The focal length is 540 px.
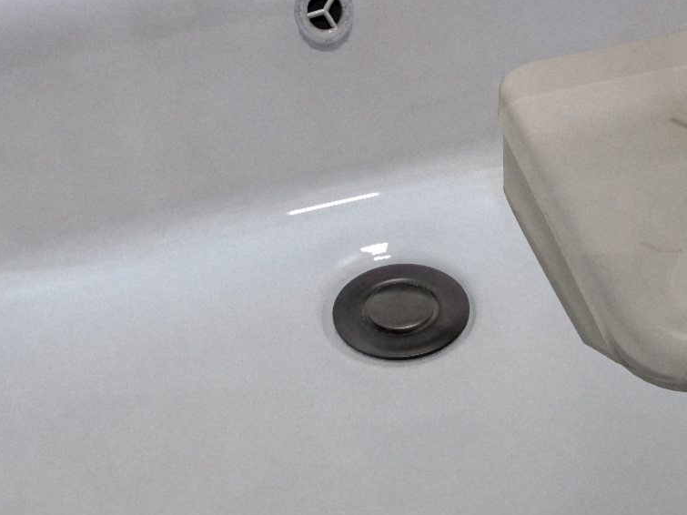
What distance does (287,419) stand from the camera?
0.201 meters

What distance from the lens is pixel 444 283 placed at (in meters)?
0.257

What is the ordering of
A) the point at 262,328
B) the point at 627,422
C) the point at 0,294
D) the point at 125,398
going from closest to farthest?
the point at 627,422
the point at 125,398
the point at 262,328
the point at 0,294

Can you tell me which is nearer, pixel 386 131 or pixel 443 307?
pixel 443 307

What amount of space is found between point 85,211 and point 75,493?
14.7cm

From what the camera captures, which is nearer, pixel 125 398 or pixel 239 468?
pixel 239 468

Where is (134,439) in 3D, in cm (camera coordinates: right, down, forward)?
(-7.7, 6.7, 20.0)

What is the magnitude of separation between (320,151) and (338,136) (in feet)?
0.041

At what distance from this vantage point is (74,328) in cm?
25.2

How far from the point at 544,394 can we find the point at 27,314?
232 mm

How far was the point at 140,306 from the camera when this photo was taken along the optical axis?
262 millimetres

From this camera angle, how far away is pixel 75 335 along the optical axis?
248 mm

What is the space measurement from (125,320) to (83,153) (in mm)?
86

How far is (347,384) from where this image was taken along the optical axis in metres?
0.213

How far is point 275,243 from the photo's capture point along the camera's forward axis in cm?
28.5

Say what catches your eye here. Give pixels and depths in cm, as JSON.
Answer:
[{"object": "sink drain stopper", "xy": [383, 306], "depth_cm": 24.9}]

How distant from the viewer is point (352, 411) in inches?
7.89

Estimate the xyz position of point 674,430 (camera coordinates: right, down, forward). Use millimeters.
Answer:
(104, 55, 171)
